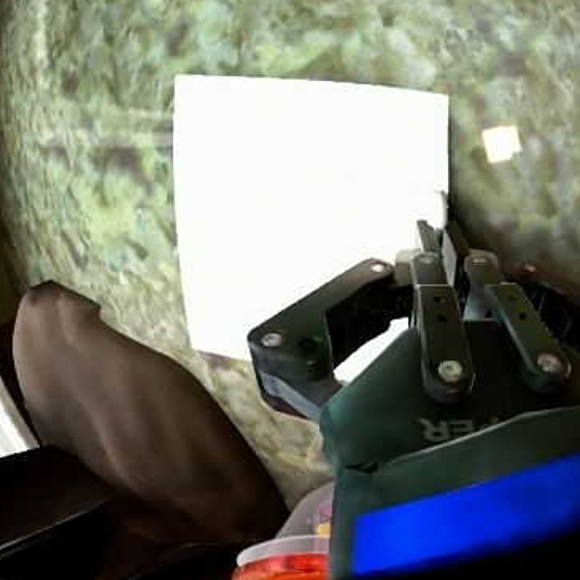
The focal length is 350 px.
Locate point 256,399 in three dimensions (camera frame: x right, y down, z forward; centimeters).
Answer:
(-2.5, 7.7, 23.9)

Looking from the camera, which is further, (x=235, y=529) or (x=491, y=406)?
(x=235, y=529)

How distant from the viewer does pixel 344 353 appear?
11.7 centimetres

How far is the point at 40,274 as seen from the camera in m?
0.287

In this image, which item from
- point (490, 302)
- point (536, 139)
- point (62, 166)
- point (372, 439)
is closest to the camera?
point (372, 439)

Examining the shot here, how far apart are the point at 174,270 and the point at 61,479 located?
205mm

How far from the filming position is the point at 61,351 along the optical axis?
0.257 meters

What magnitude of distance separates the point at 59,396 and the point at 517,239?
1.139ft

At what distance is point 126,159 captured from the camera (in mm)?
208

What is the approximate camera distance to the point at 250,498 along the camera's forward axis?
0.856 ft

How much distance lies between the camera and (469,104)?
134mm

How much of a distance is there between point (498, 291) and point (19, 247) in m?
0.397

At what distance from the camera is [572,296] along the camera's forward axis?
3.52 inches

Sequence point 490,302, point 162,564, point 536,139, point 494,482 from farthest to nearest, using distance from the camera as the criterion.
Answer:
point 162,564, point 536,139, point 490,302, point 494,482

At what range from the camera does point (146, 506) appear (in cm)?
25.5

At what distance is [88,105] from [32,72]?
0.108 meters

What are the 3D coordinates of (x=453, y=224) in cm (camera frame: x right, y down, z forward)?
(7.5, -2.9, 14.7)

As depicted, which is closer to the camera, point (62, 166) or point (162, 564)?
point (62, 166)

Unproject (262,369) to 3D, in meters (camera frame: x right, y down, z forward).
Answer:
(-0.008, 0.022, 0.094)

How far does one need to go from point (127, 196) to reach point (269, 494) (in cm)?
25.3

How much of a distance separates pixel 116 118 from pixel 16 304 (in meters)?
0.269

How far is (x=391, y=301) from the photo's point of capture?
0.123m

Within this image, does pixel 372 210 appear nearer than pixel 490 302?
No
